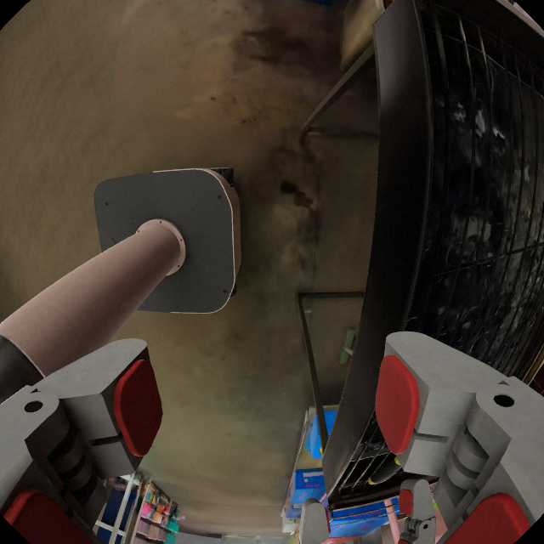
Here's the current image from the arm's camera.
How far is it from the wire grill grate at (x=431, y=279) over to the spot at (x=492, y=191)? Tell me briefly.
13.7 cm
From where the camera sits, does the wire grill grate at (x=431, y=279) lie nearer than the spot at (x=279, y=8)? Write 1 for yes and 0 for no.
1
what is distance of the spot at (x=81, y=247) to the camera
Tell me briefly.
I'd estimate 100.4 cm.
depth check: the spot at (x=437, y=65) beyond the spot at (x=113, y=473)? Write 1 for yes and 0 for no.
1
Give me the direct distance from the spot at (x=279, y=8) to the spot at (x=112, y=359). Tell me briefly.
Roughly 124.0 cm.
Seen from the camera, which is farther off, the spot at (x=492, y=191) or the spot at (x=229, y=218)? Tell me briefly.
That would be the spot at (x=229, y=218).
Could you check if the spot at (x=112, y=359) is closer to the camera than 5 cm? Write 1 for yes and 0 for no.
0
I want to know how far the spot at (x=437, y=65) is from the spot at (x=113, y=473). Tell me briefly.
~34.7 cm
